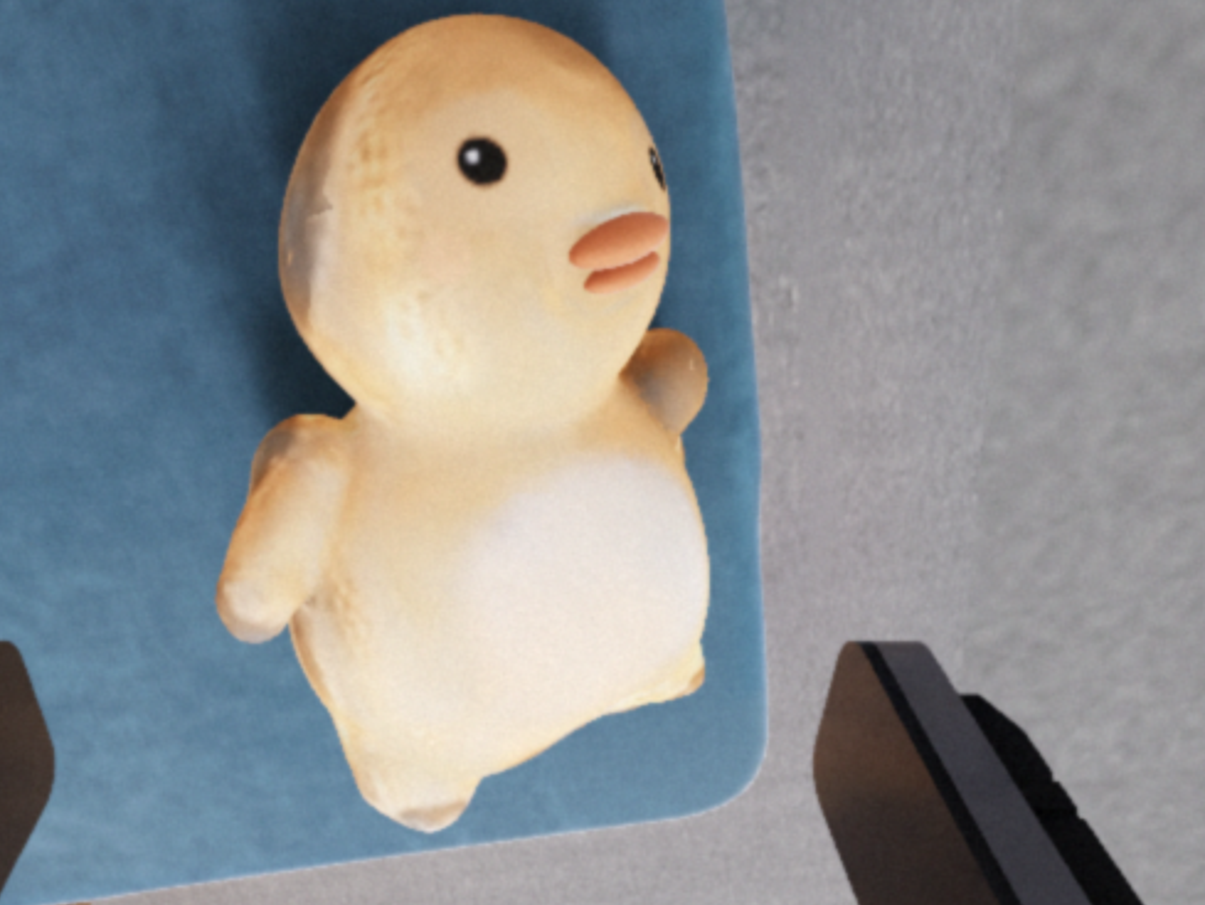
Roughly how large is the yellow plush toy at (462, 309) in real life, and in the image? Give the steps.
True span ≈ 19.8 cm
Opposite edges: (462, 14), (462, 813)
Span in the image = 813 − 14 = 799 px
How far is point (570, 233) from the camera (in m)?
0.183
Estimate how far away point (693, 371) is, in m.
0.247
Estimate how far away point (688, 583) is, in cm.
24.0
